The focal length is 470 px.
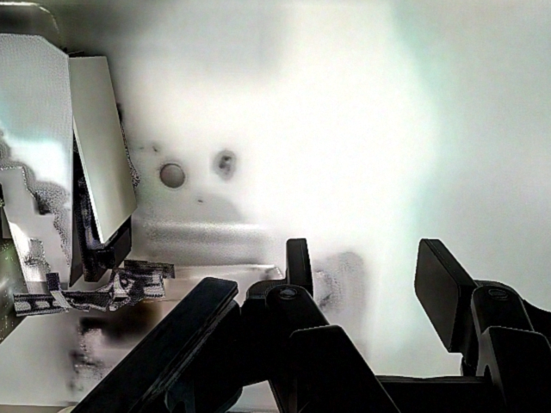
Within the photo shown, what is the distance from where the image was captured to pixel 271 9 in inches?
18.46

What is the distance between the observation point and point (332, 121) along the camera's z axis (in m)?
0.504

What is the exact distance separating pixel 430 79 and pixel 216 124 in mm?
232

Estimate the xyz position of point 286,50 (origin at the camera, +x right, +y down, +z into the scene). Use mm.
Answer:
(11, -161, 481)

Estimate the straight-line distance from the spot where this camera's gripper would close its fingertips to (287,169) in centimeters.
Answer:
35.8

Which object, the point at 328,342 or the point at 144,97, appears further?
the point at 144,97

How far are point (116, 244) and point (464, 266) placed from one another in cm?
39.7

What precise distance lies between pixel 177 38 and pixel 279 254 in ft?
0.866

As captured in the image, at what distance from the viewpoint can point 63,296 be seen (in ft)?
1.327

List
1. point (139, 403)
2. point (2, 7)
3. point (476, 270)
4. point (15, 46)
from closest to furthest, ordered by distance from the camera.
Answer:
point (139, 403), point (15, 46), point (2, 7), point (476, 270)

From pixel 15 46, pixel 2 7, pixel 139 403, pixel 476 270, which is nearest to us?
pixel 139 403

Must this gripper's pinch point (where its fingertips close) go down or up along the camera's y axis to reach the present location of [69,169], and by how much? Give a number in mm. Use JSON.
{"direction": "up", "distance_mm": 52}

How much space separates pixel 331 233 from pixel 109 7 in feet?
1.108

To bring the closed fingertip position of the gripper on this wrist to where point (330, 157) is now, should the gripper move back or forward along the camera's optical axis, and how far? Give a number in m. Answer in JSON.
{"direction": "forward", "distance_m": 0.347}

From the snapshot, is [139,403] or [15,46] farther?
[15,46]

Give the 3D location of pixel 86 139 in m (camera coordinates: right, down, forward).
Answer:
(-0.167, -0.059, 0.412)

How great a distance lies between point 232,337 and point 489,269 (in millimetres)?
519

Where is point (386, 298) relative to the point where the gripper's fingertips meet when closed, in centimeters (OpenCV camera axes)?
(10.5, 9.4, 40.3)

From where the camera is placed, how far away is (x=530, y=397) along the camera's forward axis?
80mm

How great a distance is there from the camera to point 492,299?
0.119m

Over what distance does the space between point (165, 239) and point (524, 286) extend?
43.5 centimetres

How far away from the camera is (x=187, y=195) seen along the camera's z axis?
1.752 feet

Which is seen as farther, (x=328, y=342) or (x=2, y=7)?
(x=2, y=7)

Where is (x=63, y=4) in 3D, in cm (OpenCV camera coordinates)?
(-21.5, -20.4, 47.1)

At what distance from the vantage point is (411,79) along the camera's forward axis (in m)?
0.488

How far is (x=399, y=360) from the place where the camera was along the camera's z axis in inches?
23.62

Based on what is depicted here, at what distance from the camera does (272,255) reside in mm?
556
